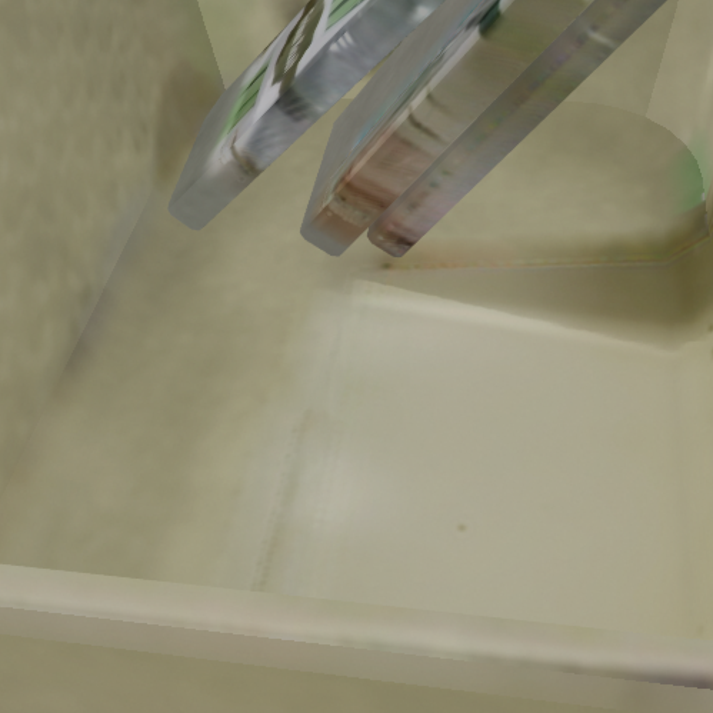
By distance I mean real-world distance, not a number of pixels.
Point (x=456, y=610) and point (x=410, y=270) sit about 114 mm from each other.
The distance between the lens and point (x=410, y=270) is 300 mm.
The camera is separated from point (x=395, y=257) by 305 mm.
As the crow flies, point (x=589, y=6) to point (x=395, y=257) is 99 mm.
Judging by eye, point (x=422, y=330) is 282 mm from the camera.
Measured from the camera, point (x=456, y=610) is 223 mm away.
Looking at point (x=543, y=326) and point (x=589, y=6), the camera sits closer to point (x=589, y=6).
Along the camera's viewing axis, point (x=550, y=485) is 243 mm out.
